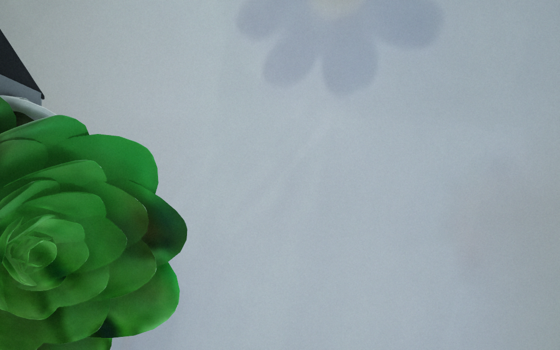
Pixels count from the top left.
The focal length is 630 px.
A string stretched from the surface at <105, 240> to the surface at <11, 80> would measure 4.8cm.
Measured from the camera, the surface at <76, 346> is 13.2cm away.
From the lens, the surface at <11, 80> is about 14.4cm away.
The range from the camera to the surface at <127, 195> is 12.0cm.
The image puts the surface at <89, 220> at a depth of 12.3cm.
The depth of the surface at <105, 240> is 12.4cm.
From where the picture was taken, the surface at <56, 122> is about 11.1cm away.
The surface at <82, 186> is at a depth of 12.1cm.
